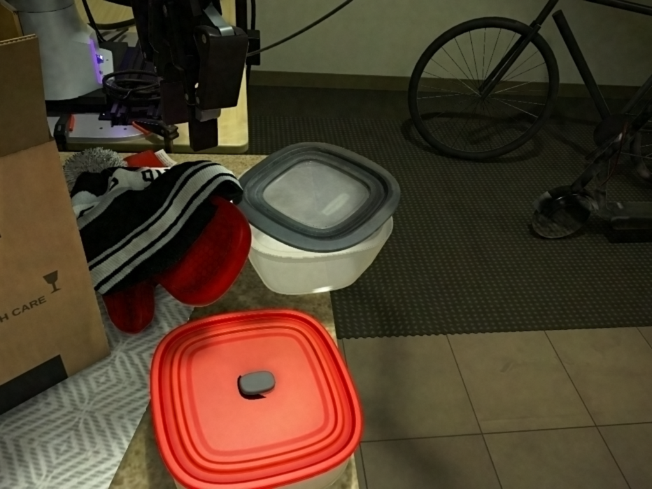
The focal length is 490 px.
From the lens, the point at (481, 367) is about 1.54 meters away.
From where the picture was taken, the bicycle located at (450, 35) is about 2.11 meters away.
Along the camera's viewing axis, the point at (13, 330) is 0.39 meters out.
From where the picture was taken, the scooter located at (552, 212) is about 1.94 meters away.
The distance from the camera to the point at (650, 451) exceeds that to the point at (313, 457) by 1.01 meters.
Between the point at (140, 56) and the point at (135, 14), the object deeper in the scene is the point at (140, 56).
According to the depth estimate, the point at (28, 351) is 0.41 meters from the camera.
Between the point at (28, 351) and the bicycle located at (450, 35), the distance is 2.12 meters.
